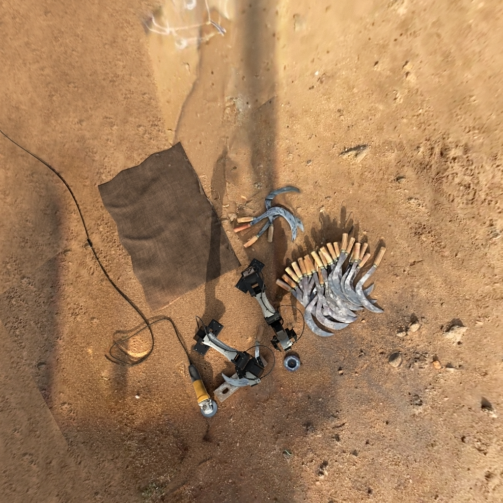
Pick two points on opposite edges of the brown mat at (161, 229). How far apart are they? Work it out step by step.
Physical size ≈ 62.9 cm
Endpoints: (123, 247), (213, 205)
Size in pixels = √((213 - 123)² + (247 - 205)²) = 99 px
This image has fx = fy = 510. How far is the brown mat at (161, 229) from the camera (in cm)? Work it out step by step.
Distance = focal length × physical size / size in pixels = 510 × 62.9 / 99 = 324.0 cm
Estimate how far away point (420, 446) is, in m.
2.726
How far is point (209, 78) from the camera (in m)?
3.522
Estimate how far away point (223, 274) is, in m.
3.119
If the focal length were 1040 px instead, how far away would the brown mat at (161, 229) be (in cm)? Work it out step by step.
Distance = focal length × physical size / size in pixels = 1040 × 62.9 / 99 = 660.8 cm
